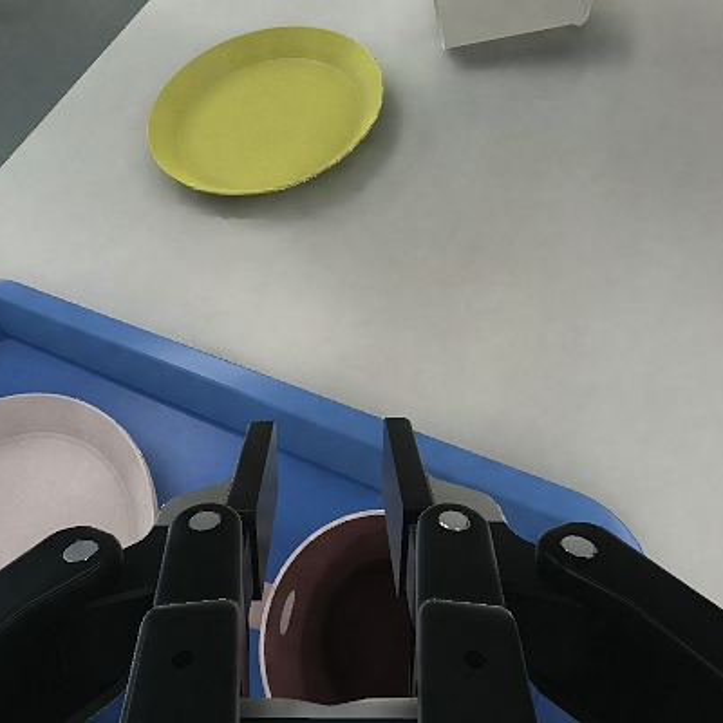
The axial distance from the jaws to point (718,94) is 0.29 m.
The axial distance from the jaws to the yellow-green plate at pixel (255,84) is 0.38 m.
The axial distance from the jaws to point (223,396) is 0.15 m.
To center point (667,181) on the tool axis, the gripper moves 0.21 m right and 0.05 m up.
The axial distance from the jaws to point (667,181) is 0.24 m.
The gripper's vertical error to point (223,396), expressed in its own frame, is 0.06 m down.
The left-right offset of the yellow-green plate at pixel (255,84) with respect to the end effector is 0.06 m left.
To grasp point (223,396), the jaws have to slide left.
